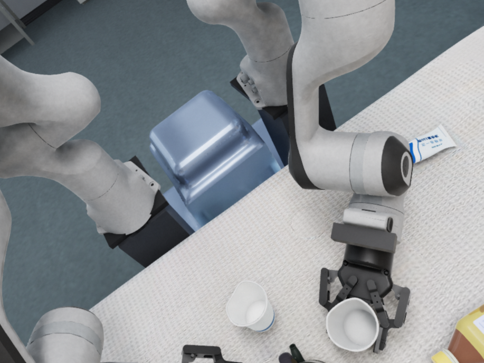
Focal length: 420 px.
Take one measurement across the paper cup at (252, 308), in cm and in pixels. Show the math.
Actual size ≈ 6.9 cm
Endpoints: (242, 326), (264, 289)
Size in pixels = √((264 - 242)² + (326 - 289)²) = 43 px
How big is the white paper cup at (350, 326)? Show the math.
Actual size ≈ 7.5 cm
Endpoints: (334, 343), (371, 307)
Size in pixels = √((371 - 334)² + (343 - 307)²) = 52 px
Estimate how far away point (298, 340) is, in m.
0.714
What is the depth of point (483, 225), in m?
0.709
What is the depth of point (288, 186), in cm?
90.0
